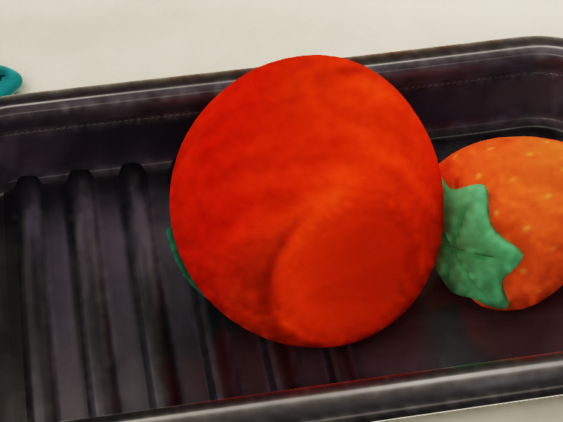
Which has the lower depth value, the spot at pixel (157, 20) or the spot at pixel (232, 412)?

The spot at pixel (232, 412)

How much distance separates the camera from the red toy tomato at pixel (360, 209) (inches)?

15.8 inches

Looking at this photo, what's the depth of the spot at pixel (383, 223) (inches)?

16.0 inches

